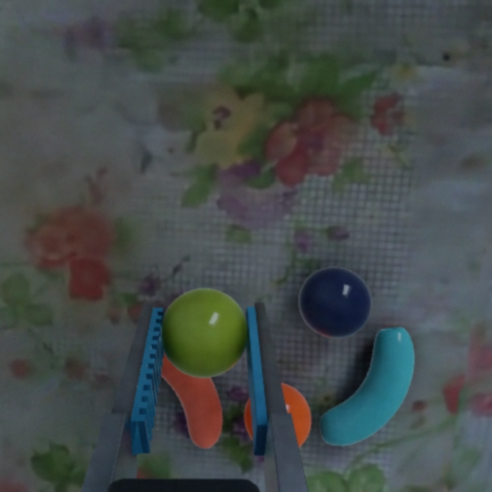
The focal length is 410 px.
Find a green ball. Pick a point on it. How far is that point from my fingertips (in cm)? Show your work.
Where the fingertips would meet: pixel (204, 321), depth: about 15.6 cm
Green ball: pixel (204, 337), depth: about 13.7 cm
Ahead = object depth - fingertip depth = 13.7 - 15.6 = -1.9 cm
Right of the fingertips: about 0.1 cm
Down from the fingertips: about 0.2 cm
Straight-line distance = sqrt(ahead^2 + right^2 + down^2) = sqrt((-1.9)^2 + 0.1^2 + 0.2^2) = 1.9 cm
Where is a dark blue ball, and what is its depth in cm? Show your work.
Position in the image: (329, 289)
Edge pixels: (309, 276), (360, 328)
Span in the image = sqrt((360 - 309)^2 + (328 - 276)^2) = 73 px
Actual span: about 3.1 cm
Depth = focal length * actual span / span in the image = 410 * 3.1 / 73 = 17.4 cm
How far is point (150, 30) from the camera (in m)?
0.191
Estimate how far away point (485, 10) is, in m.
0.179
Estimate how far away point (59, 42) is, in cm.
19.5
